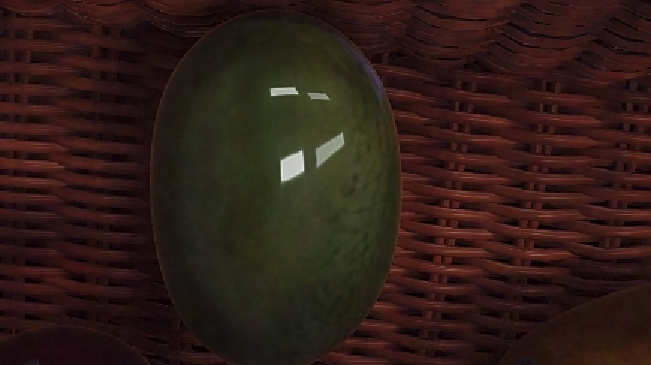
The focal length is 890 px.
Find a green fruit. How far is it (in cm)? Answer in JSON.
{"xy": [271, 151], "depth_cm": 17.7}
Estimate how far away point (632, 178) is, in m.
0.231
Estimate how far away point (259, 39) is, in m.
0.182
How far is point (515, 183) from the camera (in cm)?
23.6
